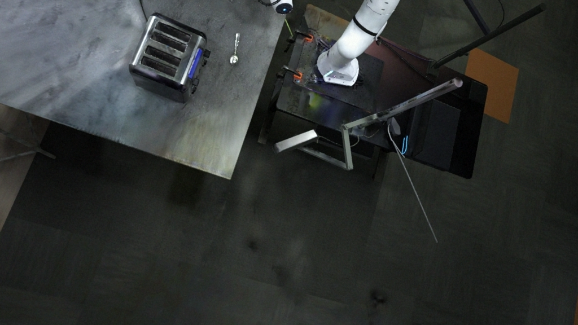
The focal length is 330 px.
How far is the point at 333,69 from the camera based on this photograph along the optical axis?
156.8cm

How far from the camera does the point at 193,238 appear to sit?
2.379 m

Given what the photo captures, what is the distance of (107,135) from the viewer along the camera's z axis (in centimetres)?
141.8

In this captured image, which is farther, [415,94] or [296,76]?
[415,94]

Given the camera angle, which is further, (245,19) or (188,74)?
(245,19)

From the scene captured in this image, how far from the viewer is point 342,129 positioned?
1307 millimetres

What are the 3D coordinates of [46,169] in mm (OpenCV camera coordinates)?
(-1598, 47, 2175)

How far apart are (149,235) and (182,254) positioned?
26.5 cm

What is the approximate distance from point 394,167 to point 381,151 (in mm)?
244

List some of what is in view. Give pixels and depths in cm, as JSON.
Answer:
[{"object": "robot desk", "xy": [336, 107], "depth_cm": 171.2}]

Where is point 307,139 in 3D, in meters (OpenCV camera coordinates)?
(0.064, -0.080, 1.122)

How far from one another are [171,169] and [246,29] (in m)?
1.218

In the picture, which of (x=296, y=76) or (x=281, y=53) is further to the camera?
(x=281, y=53)

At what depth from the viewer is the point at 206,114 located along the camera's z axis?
5.046 ft

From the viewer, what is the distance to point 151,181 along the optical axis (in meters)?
2.339

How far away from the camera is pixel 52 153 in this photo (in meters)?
2.192

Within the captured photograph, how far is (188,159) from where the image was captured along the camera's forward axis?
4.913 ft

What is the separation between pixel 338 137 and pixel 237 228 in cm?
100.9
